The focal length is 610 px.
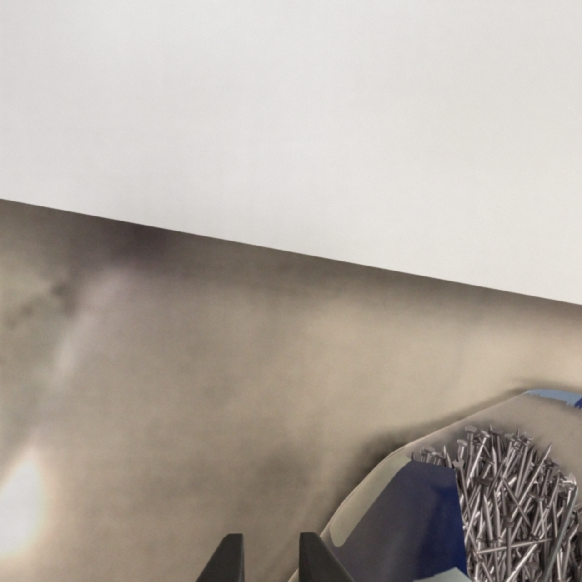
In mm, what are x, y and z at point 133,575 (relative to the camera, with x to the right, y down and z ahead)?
(-49, 89, 190)

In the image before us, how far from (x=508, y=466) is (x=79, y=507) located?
5.08 inches

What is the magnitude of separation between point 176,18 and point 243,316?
0.09m

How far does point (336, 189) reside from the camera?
11.5cm

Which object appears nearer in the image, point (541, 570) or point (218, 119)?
point (218, 119)

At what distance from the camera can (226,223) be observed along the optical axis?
114 millimetres

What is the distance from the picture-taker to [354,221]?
117 mm

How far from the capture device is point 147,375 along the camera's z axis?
0.579ft

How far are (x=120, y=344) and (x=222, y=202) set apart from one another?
78 millimetres

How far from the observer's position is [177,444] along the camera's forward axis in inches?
7.14

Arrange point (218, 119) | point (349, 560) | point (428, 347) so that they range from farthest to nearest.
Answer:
point (428, 347) → point (349, 560) → point (218, 119)

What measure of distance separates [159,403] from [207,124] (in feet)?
0.32

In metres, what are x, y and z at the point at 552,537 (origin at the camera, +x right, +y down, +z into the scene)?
(0.078, 0.074, 0.181)

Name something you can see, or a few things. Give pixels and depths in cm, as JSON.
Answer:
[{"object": "grey nail", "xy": [549, 567], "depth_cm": 17.7}]

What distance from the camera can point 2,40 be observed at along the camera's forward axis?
10.1 centimetres

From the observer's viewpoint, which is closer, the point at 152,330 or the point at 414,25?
the point at 414,25

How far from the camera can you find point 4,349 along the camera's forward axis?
0.17 meters

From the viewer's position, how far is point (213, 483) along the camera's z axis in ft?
0.60
